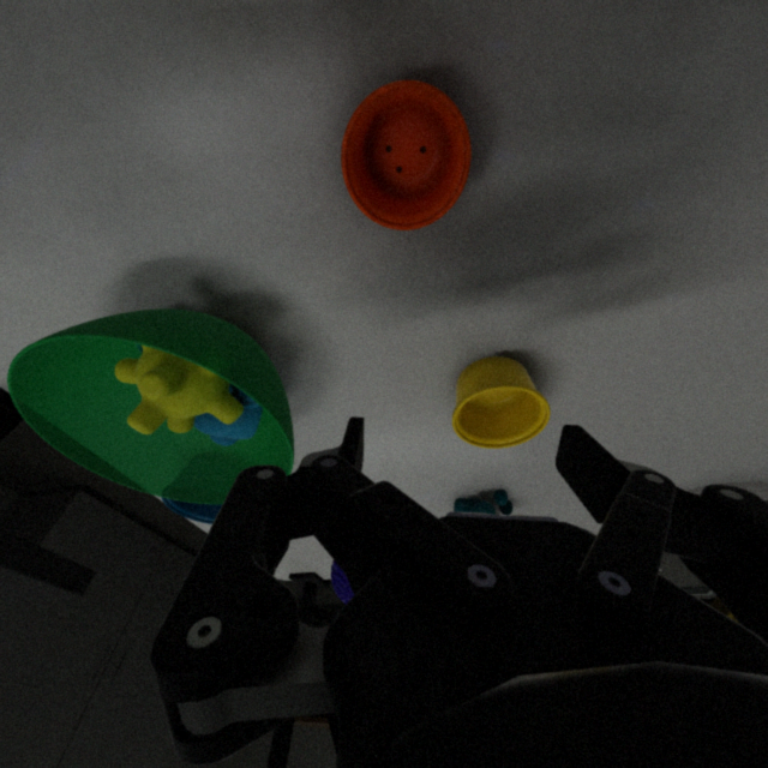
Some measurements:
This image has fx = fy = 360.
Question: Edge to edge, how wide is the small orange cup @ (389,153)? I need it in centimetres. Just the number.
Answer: 5.4

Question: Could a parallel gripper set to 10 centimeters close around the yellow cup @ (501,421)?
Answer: Yes

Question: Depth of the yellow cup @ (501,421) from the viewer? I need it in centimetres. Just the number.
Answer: 27.5

